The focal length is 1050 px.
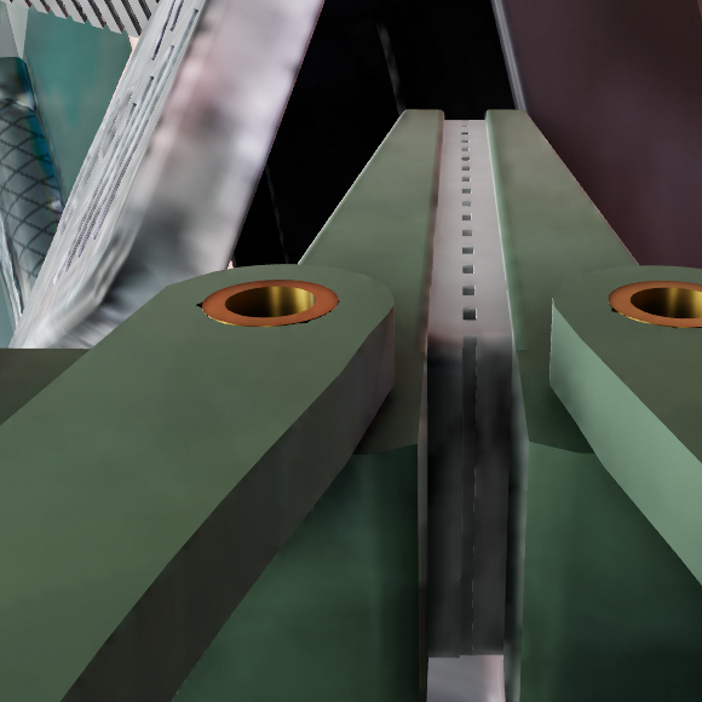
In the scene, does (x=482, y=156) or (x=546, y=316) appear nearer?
(x=546, y=316)

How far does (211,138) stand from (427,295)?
5.2 centimetres

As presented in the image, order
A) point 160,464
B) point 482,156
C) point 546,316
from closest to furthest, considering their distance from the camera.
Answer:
point 160,464 → point 546,316 → point 482,156

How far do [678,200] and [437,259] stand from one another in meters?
0.070

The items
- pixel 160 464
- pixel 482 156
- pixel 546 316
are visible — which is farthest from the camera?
pixel 482 156

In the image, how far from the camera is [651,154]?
128 millimetres

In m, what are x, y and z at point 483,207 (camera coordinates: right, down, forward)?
(0.011, -0.011, 0.082)

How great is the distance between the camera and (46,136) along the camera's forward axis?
638 mm

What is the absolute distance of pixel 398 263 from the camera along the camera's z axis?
6.7 centimetres

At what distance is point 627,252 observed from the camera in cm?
6.8

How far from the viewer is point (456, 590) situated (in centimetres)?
6.3

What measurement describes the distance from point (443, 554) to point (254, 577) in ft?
0.097

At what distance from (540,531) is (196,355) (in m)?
0.016

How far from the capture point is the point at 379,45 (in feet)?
0.704

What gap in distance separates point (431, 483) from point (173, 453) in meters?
0.028

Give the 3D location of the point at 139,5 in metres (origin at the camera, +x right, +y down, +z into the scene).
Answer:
(-0.042, -0.069, 0.212)

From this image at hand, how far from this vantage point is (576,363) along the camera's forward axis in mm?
43

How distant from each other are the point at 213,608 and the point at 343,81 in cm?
20.0

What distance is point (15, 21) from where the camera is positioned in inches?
26.07

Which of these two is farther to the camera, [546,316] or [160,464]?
[546,316]

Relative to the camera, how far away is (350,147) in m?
0.220

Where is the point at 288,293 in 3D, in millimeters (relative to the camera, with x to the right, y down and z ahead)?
(-3, -3, 49)
